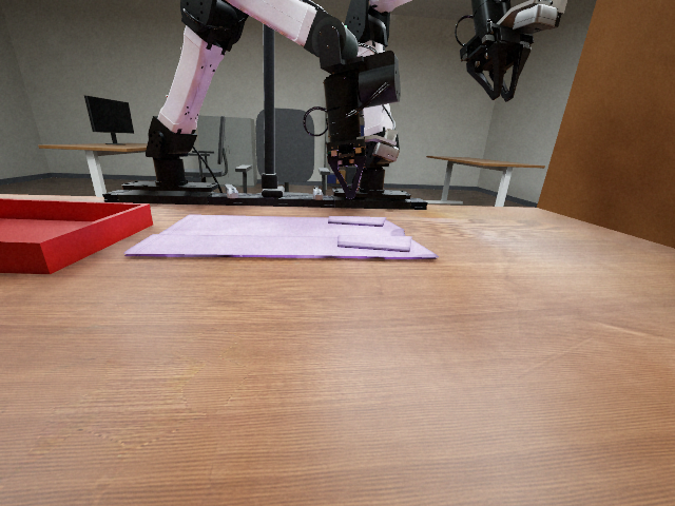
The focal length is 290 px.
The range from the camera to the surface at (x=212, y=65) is 0.586 metres.
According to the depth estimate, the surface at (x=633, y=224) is 0.621 metres from the camera.
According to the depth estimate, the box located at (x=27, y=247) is 0.329 metres from the camera.
